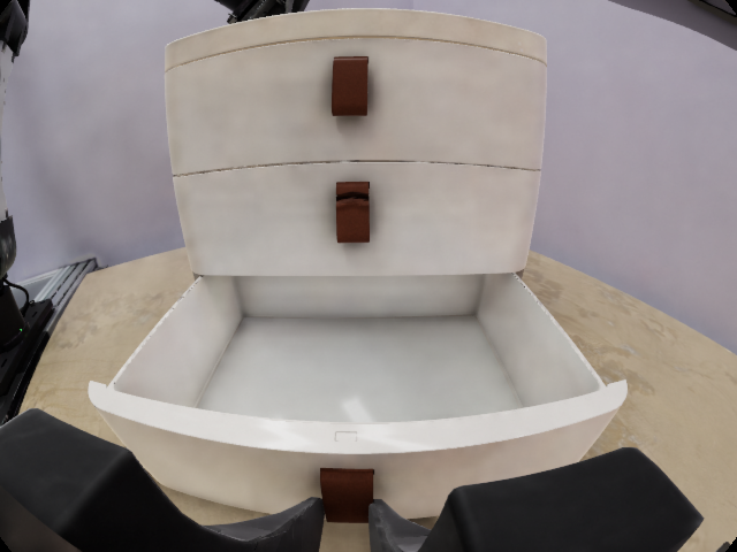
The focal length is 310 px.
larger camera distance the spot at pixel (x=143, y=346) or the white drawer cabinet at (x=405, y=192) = the white drawer cabinet at (x=405, y=192)
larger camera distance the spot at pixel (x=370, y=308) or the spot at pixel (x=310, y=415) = the spot at pixel (x=370, y=308)
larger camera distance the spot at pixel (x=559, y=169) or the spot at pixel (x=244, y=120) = the spot at pixel (x=559, y=169)
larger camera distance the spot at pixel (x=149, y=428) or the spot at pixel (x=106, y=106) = the spot at pixel (x=106, y=106)
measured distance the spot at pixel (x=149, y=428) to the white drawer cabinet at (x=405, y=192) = 0.184m
